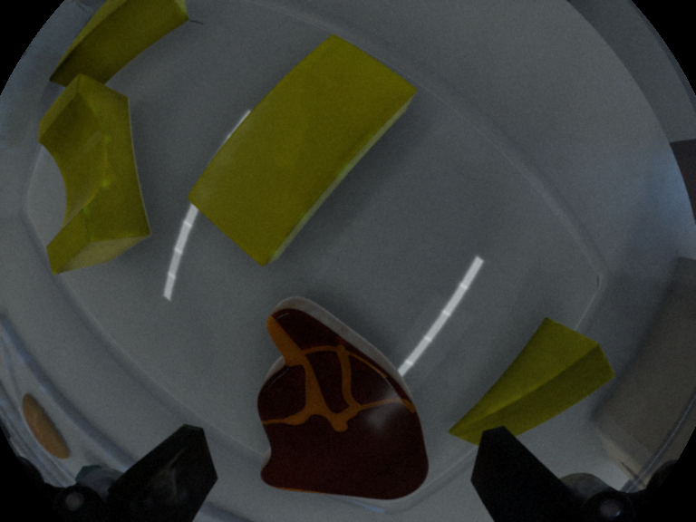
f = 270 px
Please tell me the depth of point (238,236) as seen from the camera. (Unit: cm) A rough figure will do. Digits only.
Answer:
6
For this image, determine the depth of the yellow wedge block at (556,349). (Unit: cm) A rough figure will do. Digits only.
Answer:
7
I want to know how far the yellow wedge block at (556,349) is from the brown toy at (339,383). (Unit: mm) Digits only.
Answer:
73
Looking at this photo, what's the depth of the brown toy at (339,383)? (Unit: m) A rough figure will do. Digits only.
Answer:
0.07
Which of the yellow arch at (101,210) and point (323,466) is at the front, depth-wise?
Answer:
yellow arch at (101,210)
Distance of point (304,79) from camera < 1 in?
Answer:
no
